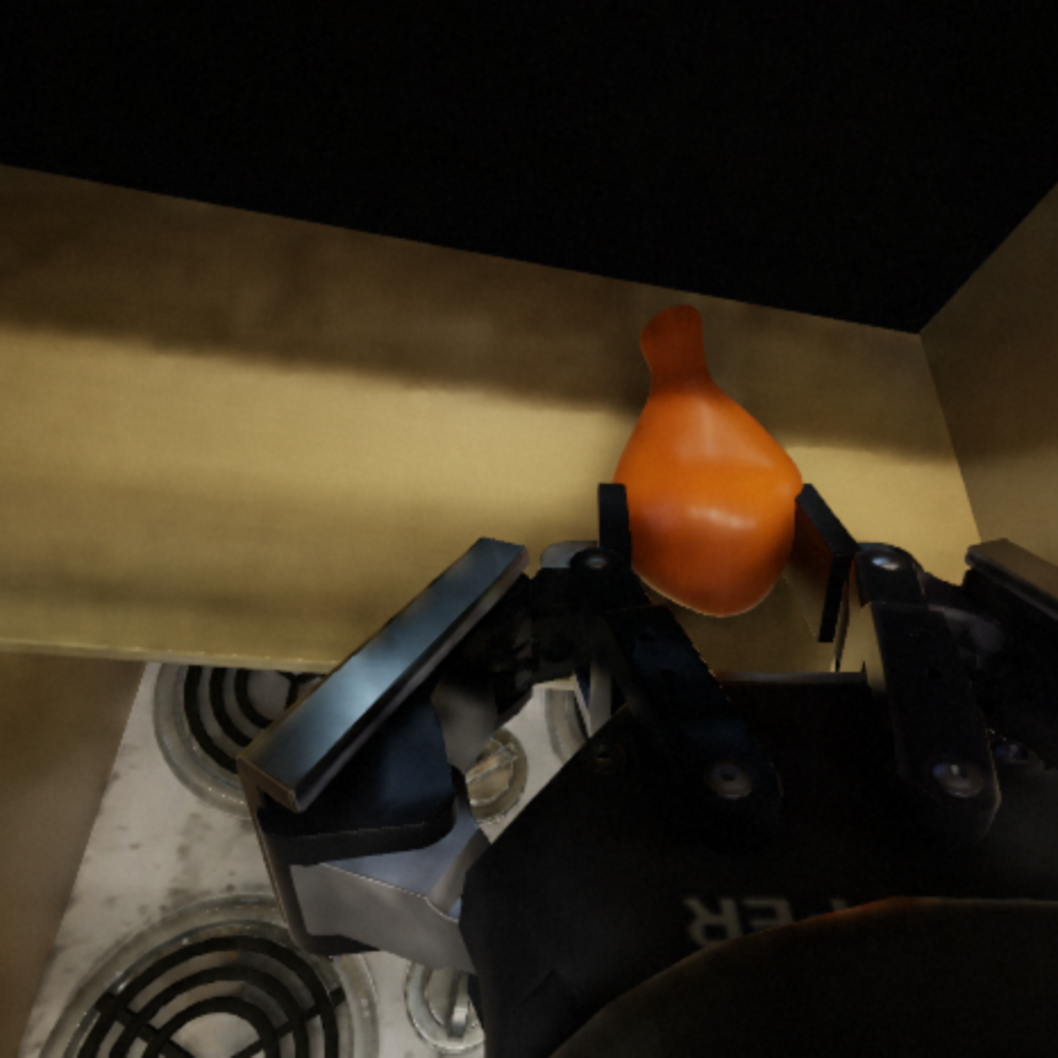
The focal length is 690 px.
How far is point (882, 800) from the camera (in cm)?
8.0
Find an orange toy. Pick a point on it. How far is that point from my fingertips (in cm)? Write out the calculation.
Where the fingertips would meet: pixel (702, 510), depth ≈ 17.3 cm
Orange toy: pixel (700, 439), depth ≈ 16.1 cm
Forward = object depth - fingertip depth = 16.1 - 17.3 = -1.2 cm
Right of the fingertips ≈ -0.2 cm
Down from the fingertips ≈ -1.6 cm
Straight-line distance = sqrt(forward^2 + right^2 + down^2) = sqrt((-1.2)^2 + (-0.2)^2 + (-1.6)^2) = 2.0 cm
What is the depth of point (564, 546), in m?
0.14
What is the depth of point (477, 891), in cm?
7.3
